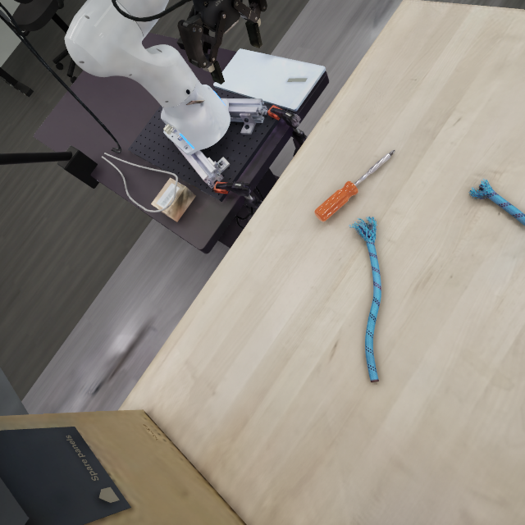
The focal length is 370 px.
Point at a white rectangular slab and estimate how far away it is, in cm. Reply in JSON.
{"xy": [275, 81], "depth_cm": 105.0}
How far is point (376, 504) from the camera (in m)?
0.505
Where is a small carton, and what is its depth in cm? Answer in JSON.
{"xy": [189, 196], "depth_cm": 101.0}
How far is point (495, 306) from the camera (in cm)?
53.2
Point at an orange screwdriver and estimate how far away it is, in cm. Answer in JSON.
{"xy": [340, 196], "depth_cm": 66.0}
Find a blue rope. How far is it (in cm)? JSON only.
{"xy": [513, 210], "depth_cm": 55.6}
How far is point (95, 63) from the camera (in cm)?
70.2
